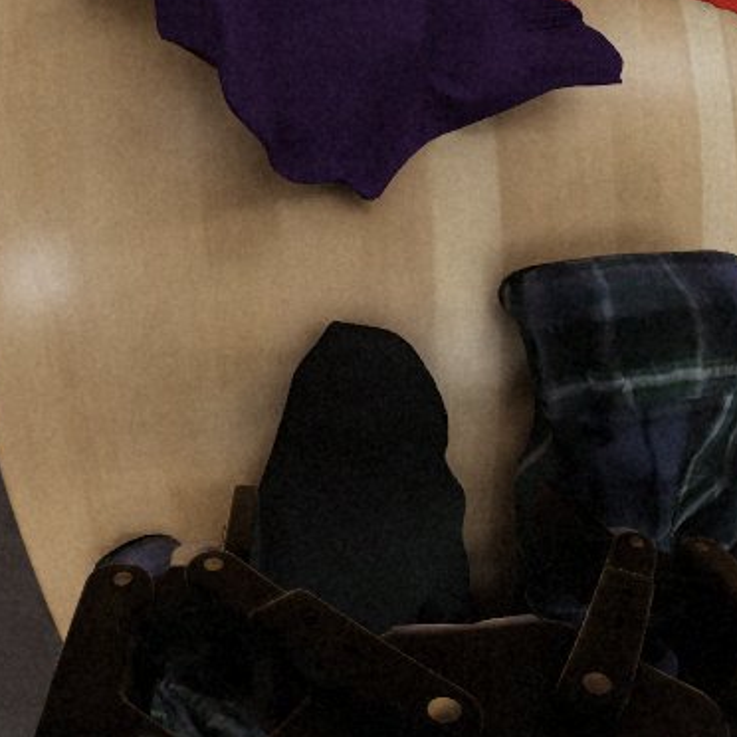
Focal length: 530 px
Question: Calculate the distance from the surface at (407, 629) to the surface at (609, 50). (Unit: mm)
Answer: Best guess: 182 millimeters.

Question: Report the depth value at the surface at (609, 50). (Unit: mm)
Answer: I'd estimate 146 millimeters.

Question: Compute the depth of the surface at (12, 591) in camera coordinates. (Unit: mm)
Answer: The camera is 1220 millimeters from the surface at (12, 591).

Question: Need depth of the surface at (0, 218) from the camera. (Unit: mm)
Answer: The depth is 151 millimeters.

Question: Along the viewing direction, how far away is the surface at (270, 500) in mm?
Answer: The depth is 171 millimeters.

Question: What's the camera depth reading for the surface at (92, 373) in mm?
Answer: The camera is 172 millimeters from the surface at (92, 373).

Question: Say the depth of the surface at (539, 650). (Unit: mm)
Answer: I'd estimate 81 millimeters.

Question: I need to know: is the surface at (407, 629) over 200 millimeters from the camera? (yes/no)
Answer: No

